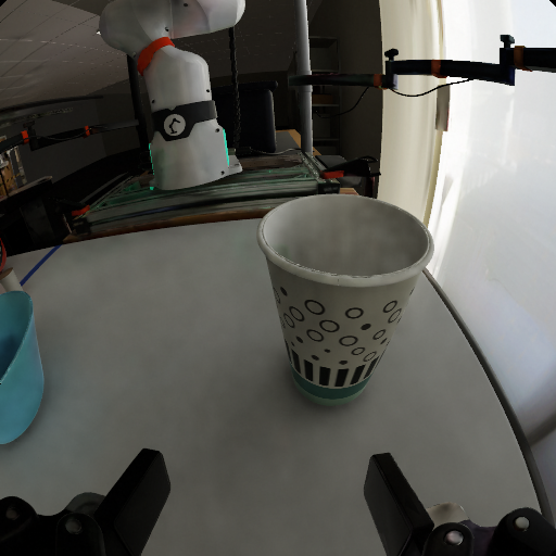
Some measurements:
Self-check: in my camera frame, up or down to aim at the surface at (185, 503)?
Down
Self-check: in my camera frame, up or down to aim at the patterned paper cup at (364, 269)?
Up
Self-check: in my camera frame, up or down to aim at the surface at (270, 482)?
Down
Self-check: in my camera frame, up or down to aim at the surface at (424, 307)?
Up
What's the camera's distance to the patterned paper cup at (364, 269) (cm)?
~16.7 cm
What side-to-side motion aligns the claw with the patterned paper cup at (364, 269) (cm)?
Right: 6.0 cm
